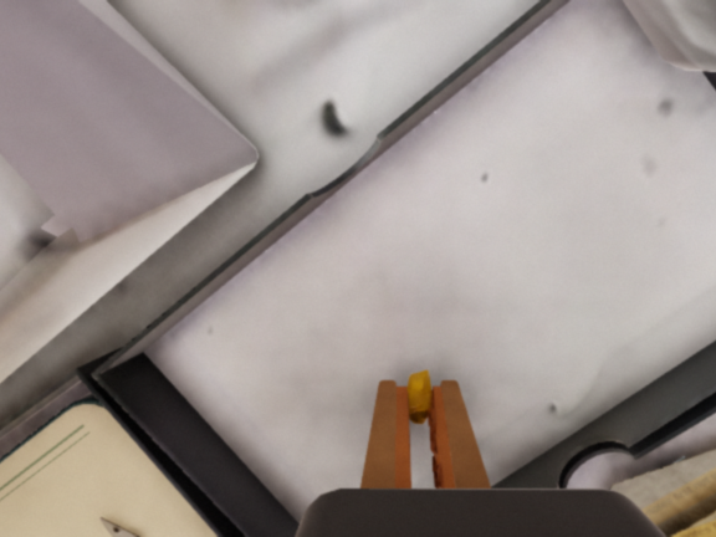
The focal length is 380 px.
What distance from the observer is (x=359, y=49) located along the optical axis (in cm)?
10.5

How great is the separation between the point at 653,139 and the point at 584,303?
0.047 m

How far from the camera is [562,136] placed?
9.7cm

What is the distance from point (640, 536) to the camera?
20 mm

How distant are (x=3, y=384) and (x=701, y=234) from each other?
0.219 m

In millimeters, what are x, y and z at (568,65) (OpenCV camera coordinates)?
(55, -53, 95)

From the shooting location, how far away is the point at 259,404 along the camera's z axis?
0.405 ft

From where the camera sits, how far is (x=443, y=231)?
106mm

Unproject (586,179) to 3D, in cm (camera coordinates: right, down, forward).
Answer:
(6.2, -2.4, 9.8)

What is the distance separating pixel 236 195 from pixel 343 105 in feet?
0.133

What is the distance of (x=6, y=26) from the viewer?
70 mm

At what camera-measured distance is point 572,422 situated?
109 mm

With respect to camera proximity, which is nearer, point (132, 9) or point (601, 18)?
point (601, 18)

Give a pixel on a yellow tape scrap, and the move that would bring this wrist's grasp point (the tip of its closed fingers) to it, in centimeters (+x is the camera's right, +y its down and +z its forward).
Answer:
(419, 395), offset (-0.1, -0.4, -0.6)

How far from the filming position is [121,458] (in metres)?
0.123
